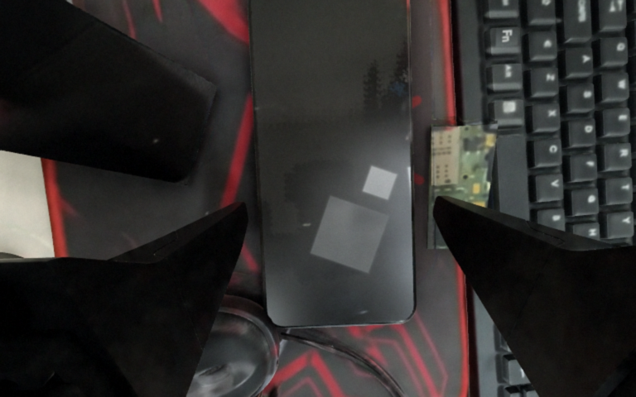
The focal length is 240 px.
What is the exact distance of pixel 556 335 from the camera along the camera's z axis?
0.200ft

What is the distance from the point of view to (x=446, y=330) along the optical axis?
0.133 meters

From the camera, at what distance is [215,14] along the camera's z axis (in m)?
0.121

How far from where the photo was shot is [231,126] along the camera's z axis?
12.3cm

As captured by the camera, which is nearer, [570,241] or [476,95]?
[570,241]

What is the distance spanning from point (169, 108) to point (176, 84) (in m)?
0.011

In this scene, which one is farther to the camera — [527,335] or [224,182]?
[224,182]

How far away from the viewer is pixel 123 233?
12.3cm

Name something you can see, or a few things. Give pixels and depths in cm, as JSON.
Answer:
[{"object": "black smartphone", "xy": [344, 208], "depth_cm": 11.7}]

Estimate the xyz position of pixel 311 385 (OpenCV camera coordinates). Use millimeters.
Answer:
(-3, 102, 131)

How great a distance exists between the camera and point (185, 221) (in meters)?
0.124

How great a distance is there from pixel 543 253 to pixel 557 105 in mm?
108

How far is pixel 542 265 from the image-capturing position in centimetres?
6.3

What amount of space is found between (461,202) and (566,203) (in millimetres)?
81

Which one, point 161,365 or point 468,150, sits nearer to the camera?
point 161,365

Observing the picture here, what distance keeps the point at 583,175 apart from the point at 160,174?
211 millimetres

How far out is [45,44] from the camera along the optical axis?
0.248ft

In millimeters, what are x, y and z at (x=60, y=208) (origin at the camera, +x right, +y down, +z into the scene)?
(-130, 5, 121)
